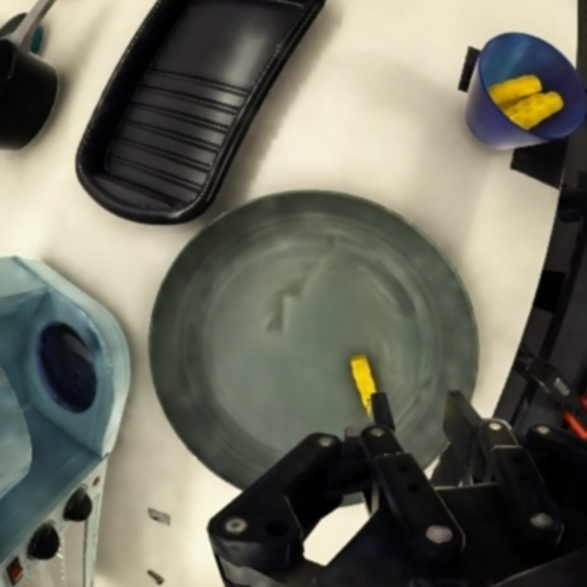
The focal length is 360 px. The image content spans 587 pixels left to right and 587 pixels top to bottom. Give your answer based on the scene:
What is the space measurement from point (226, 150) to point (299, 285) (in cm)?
11.5

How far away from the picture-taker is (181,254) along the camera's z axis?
250 mm

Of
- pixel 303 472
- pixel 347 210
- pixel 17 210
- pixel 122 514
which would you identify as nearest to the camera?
pixel 303 472

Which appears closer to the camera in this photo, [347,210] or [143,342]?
[347,210]

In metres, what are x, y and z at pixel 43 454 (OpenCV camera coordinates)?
(-0.234, 0.133, 0.248)

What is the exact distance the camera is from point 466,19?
8.95 inches

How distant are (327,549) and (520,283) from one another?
0.32 m

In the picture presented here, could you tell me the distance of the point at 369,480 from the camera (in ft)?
0.36

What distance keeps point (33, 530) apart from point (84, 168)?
29.1 centimetres

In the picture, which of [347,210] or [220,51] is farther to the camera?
[220,51]

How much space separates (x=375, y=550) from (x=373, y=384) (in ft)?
0.66

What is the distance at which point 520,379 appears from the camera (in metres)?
0.95

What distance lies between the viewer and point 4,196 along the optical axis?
32.1 centimetres

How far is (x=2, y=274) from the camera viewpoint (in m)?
0.24

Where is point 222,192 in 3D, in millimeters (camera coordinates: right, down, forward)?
(-58, -82, 279)

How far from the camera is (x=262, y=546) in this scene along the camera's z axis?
0.07 m

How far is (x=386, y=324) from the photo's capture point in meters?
0.26

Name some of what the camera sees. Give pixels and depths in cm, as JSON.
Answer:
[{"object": "black saucepan", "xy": [13, 121], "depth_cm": 25.2}, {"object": "light blue coffee maker", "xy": [47, 369], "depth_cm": 28.1}, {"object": "blue cup", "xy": [508, 62], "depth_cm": 18.9}, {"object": "black tray", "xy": [135, 137], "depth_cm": 28.3}]
